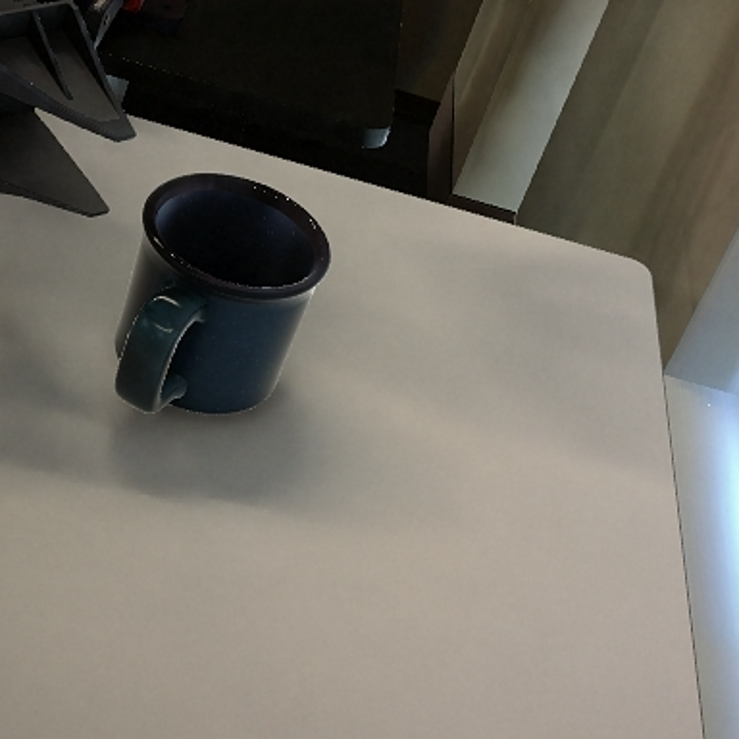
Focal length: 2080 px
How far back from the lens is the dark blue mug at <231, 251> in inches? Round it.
Roughly 46 inches
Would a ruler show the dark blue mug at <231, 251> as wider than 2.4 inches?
Yes
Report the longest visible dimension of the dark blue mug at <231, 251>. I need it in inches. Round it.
Roughly 5 inches
